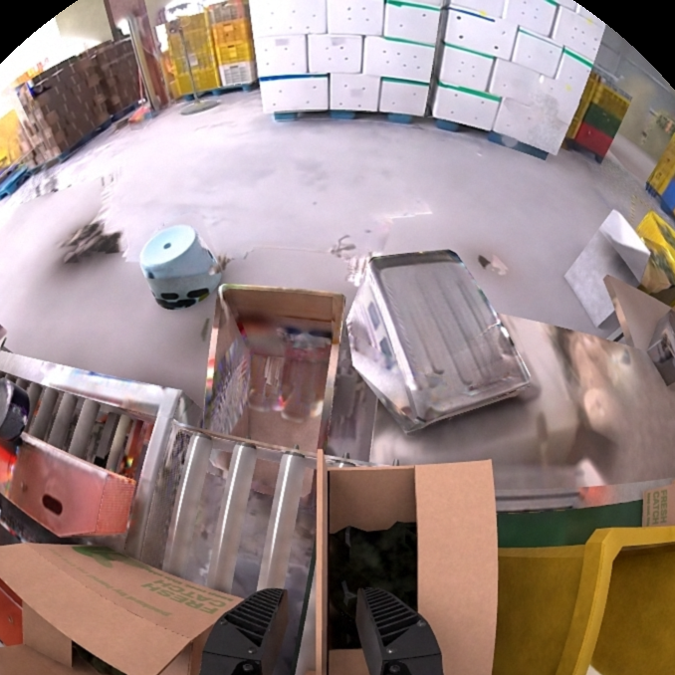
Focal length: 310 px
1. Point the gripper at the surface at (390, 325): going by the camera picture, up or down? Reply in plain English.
It has to go up to point at the surface at (390, 325).
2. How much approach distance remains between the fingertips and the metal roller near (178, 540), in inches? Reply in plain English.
5.4 inches in the pointing direction.
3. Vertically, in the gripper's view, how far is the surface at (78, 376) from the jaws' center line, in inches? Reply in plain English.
It's 5.7 inches up.
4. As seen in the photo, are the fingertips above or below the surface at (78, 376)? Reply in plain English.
In the photo, the fingertips are below the surface at (78, 376).
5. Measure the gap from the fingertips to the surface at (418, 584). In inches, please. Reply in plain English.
Around 2.3 inches to the surface at (418, 584).
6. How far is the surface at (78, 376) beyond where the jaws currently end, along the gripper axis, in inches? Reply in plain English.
Looks like 7.9 inches.
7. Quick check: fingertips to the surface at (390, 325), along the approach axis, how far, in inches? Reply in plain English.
13.7 inches from the fingertips.
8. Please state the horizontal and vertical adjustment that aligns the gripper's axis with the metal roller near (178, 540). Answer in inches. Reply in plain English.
The in-plane displacement from the gripper axis to the metal roller near (178, 540) amounts to 5.9 inches left and 1.3 inches down.
